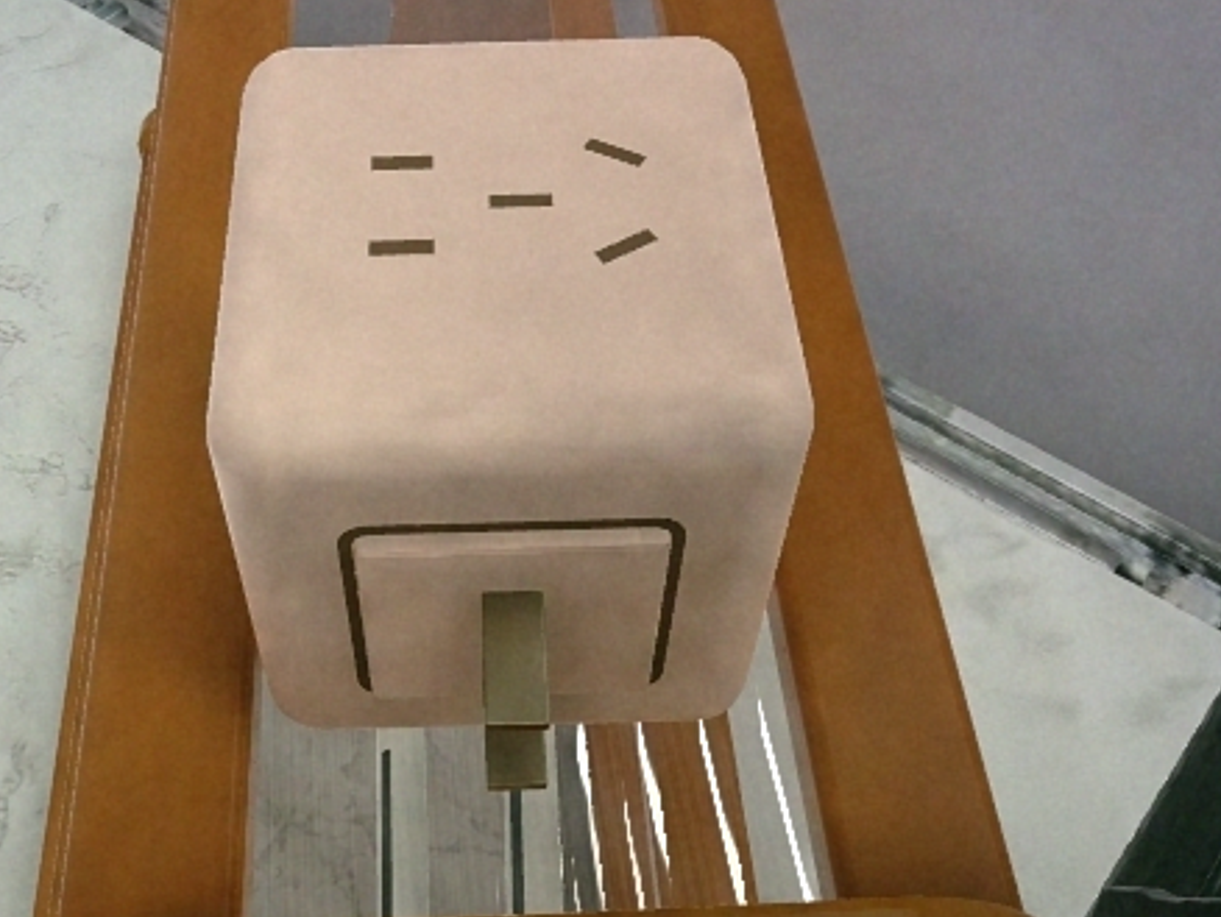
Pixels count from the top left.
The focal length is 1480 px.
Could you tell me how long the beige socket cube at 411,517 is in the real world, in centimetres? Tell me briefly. End to end, the beige socket cube at 411,517 spans about 8cm.
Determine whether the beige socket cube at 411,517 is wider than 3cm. Yes.
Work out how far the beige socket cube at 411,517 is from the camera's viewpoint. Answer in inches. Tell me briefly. The beige socket cube at 411,517 sits 6in from the camera.
